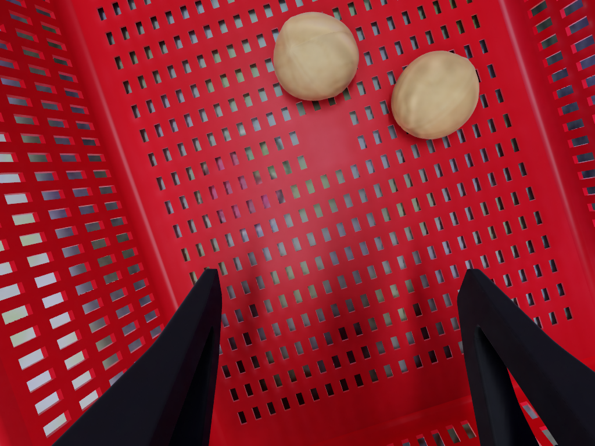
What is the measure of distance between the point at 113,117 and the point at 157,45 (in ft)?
0.128

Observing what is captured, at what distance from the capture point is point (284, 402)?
0.813 feet

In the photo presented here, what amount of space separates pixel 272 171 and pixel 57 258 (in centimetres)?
10.3

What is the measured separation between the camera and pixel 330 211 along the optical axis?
236mm

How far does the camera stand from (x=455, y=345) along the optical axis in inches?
9.35

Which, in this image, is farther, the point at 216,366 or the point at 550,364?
the point at 216,366

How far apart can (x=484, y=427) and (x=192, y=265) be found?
151 mm

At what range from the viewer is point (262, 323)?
0.239m

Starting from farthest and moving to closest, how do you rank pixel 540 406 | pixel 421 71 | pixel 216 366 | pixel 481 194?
1. pixel 481 194
2. pixel 421 71
3. pixel 216 366
4. pixel 540 406

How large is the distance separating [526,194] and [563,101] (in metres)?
0.043

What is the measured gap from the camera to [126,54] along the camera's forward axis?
23.4 centimetres

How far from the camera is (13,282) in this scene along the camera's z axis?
6.33 inches

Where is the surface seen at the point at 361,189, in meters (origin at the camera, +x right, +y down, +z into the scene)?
(0.030, -0.016, 0.235)

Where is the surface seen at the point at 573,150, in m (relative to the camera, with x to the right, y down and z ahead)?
(0.121, -0.032, 0.222)

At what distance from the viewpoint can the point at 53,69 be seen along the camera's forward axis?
214mm

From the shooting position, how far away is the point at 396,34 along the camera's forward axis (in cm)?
23.1

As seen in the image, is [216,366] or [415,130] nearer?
[216,366]
